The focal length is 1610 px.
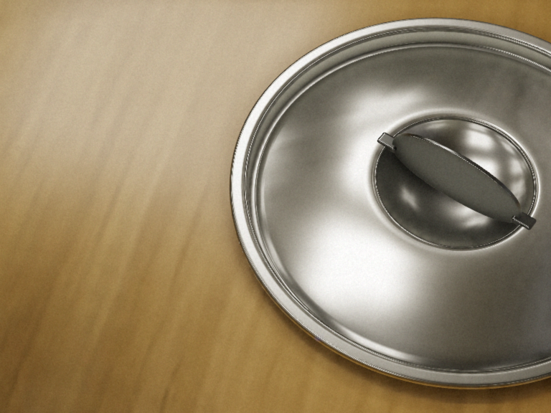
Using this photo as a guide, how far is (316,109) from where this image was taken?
456mm

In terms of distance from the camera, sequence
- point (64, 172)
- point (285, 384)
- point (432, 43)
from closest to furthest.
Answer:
1. point (285, 384)
2. point (64, 172)
3. point (432, 43)

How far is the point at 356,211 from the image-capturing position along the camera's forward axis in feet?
1.42

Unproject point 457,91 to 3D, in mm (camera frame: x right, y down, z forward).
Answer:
(51, -33, 456)

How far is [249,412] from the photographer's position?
40.6 centimetres

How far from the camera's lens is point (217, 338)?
418 millimetres

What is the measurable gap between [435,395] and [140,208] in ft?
0.31

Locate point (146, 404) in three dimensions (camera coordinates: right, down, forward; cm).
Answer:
(-3.3, 5.0, 40.7)

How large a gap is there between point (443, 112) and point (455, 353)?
0.241 feet

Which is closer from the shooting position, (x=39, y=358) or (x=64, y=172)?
(x=39, y=358)

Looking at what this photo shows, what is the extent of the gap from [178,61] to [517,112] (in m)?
0.10

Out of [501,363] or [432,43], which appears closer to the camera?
[501,363]

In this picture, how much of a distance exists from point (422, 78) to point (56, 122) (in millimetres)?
105

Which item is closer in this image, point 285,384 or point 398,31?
point 285,384

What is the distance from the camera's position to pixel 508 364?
41.5cm

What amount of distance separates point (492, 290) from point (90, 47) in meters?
0.14

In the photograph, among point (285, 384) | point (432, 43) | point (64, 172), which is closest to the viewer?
point (285, 384)

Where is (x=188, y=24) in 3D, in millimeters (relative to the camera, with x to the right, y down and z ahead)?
(-26, -54, 478)

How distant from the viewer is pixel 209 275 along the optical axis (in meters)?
0.43

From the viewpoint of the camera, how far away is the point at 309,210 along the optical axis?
43.4 centimetres

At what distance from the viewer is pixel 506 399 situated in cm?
41.1

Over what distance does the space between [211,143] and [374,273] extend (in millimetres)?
64

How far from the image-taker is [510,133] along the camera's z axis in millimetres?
447
